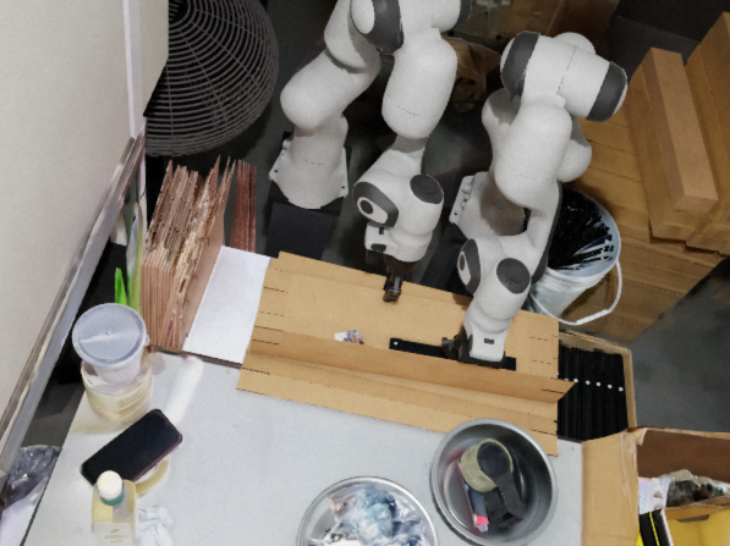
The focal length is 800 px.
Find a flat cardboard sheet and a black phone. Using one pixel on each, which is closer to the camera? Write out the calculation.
Flat cardboard sheet: pixel (290, 379), depth: about 161.1 cm
Black phone: pixel (142, 441), depth: about 142.4 cm
Compare the depths: 142.4 < 161.1
Answer: black phone
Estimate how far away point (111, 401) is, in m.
1.405
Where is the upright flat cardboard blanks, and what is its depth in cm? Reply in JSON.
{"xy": [173, 271], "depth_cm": 149.7}
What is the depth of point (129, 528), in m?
1.281
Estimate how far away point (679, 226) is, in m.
2.197
